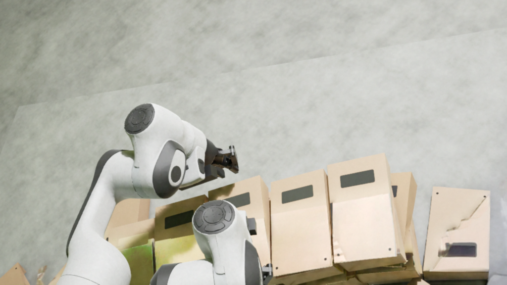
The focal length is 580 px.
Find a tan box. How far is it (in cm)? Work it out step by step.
Position in the image: (461, 258)
Edge pixels: (455, 280), (457, 188)
Size in pixels = √((457 - 455)² + (280 - 188)²) = 92 px
Physical size ≈ 22.9 cm
Depth = focal length × physical size / size in pixels = 580 × 22.9 / 92 = 144.4 cm
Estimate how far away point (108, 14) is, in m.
2.459
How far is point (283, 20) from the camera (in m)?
2.035
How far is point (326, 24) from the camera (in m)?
1.947
